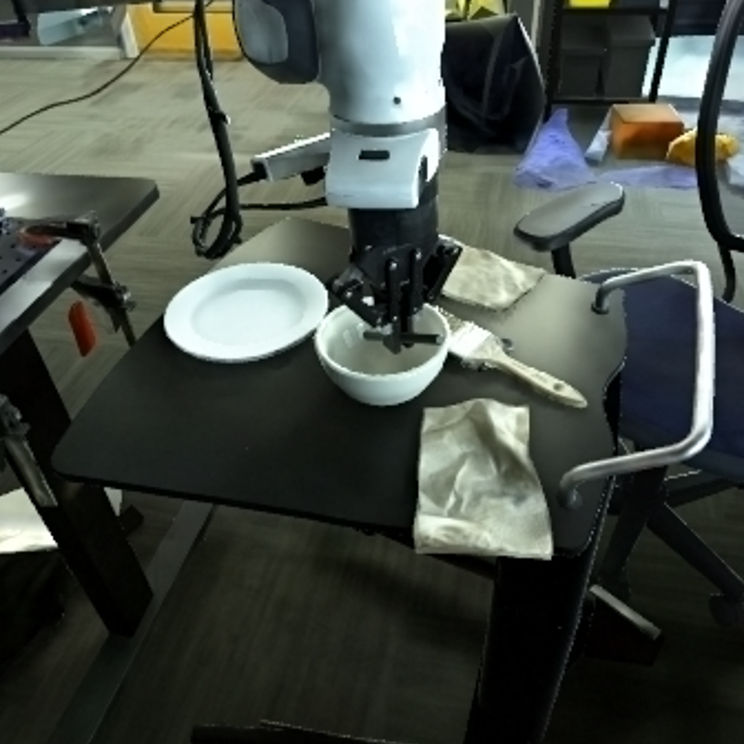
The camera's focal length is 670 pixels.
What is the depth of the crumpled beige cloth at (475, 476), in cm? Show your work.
Physical size: about 10.3 cm
Edges: (418, 474), (538, 480)
Apparent size = sqrt((538 - 418)^2 + (480 - 474)^2) = 120 px
Depth = focal length * physical size / apparent size = 670 * 10.3 / 120 = 57.5 cm
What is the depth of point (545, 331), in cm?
75.1
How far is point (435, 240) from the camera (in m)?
0.585
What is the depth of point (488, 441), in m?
0.612
